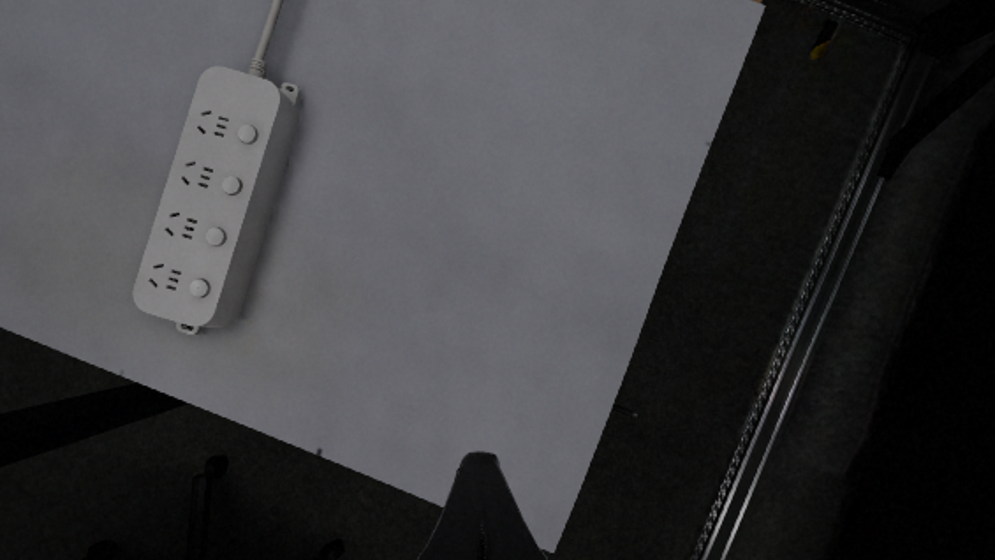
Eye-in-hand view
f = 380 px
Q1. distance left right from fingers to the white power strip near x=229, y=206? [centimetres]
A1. 19.2 cm to the left

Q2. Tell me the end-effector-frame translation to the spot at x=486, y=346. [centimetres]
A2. 1.0 cm to the right, 8.5 cm down and 21.0 cm forward

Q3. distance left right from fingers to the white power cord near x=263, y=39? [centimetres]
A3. 17.2 cm to the left

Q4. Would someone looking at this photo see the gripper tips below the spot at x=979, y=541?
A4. no

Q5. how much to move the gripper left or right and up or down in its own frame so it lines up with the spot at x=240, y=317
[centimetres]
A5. 20.2 cm to the left and 6.4 cm down

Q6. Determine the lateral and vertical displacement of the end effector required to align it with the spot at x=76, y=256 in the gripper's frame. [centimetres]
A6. 34.5 cm to the left and 1.5 cm down

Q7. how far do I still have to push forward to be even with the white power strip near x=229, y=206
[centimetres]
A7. 22.9 cm

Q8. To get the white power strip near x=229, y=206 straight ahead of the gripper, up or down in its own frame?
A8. up

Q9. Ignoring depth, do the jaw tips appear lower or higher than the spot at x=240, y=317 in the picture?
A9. lower

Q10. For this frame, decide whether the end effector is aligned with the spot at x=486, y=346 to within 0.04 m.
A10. no

